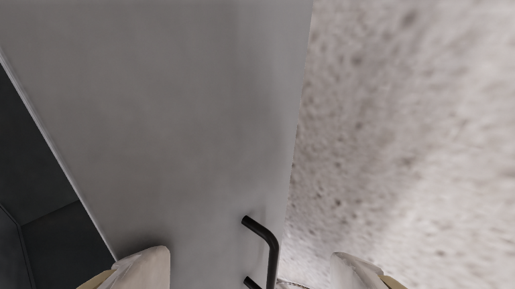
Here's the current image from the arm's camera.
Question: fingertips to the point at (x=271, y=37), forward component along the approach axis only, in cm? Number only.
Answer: 1.0

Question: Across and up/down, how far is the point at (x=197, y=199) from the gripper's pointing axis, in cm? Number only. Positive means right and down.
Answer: [-2.7, -3.1]

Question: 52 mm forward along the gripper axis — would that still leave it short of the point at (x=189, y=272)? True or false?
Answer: False

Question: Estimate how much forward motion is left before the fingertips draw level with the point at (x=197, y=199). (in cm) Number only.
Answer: 0.7

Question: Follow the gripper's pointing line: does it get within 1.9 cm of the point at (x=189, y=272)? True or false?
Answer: False

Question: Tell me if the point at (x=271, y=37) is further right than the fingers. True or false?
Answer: True

